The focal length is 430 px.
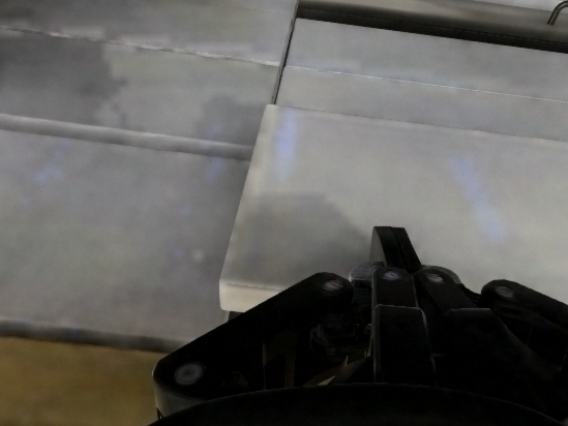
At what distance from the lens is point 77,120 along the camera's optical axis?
1.002 feet

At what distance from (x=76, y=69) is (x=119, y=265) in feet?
0.704

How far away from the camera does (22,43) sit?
0.386 metres

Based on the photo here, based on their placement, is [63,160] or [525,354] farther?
[63,160]

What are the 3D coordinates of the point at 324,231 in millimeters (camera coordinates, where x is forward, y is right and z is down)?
(189, 18, 8)

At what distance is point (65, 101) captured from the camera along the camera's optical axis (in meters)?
0.322

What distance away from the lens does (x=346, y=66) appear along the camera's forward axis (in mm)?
415

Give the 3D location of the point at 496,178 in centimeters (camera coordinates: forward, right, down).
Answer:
(22.8, 11.6, -1.9)

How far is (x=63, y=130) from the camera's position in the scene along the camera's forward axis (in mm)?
306

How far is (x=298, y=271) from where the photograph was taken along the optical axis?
0.562 ft

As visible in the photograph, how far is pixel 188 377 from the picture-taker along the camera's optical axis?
0.284ft

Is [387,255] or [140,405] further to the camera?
[140,405]

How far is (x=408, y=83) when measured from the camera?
395mm

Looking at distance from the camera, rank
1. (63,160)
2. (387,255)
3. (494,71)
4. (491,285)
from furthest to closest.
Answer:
(494,71)
(63,160)
(387,255)
(491,285)

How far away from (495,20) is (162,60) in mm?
424

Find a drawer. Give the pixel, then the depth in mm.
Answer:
(499, 66), 450 mm

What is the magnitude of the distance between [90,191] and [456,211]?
0.685 ft

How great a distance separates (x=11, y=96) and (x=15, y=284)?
0.573 feet
